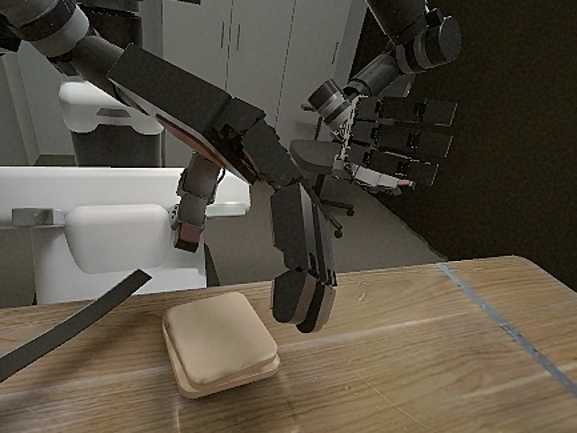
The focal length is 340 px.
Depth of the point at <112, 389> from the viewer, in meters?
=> ~0.298 meters
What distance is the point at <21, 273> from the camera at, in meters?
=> ~1.489 meters
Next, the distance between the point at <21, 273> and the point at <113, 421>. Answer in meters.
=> ~1.636 meters
